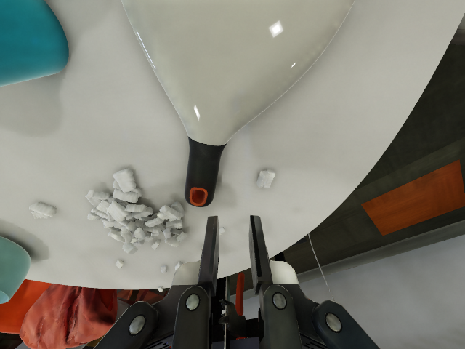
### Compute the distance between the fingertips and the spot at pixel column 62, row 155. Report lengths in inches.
8.9 in

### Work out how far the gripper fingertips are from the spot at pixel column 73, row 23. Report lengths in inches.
7.6 in

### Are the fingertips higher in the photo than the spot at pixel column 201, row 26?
No

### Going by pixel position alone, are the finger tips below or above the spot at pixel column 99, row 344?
Above

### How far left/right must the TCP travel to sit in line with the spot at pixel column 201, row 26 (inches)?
Left 0.8 in

